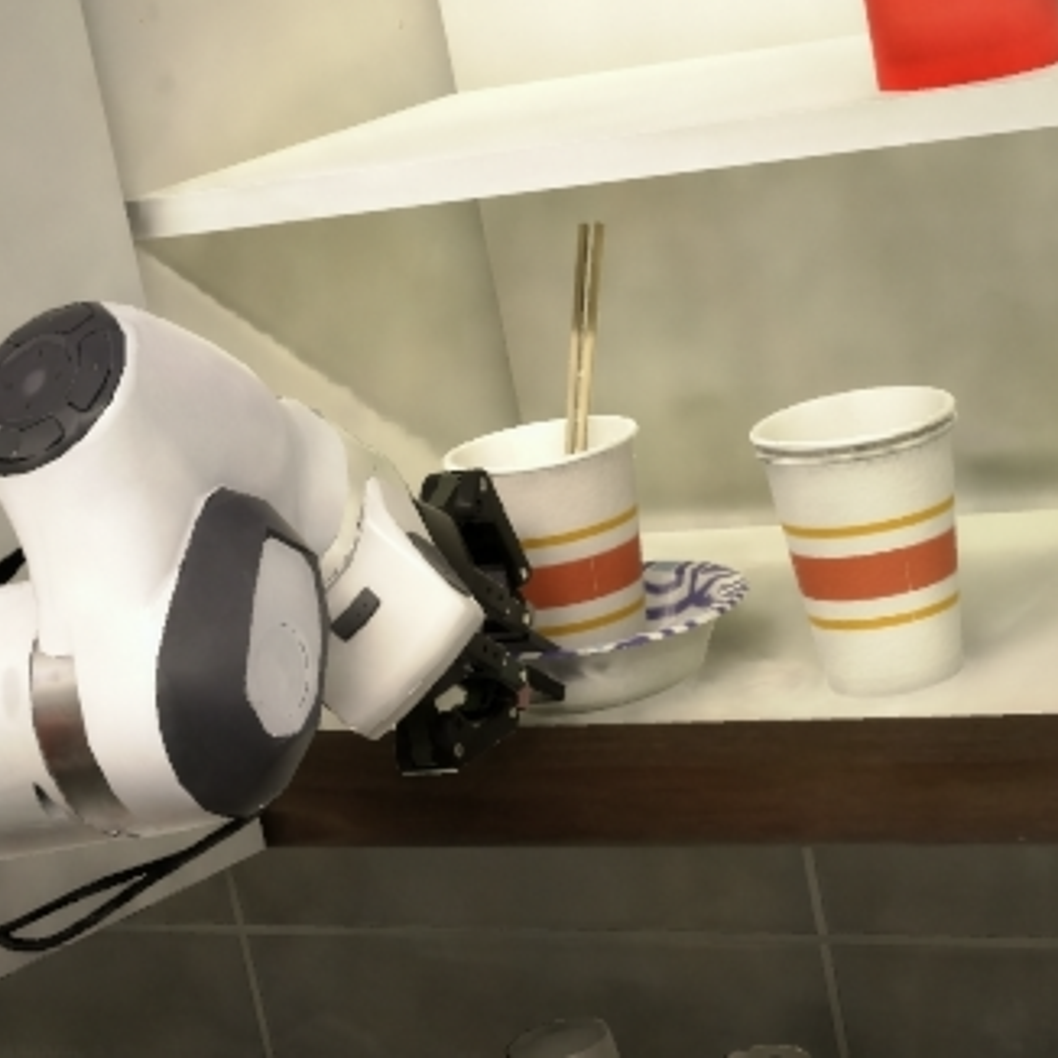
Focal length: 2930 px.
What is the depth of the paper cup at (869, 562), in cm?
124.0
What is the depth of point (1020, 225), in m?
1.45
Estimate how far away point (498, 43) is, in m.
1.55
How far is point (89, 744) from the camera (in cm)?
96.8
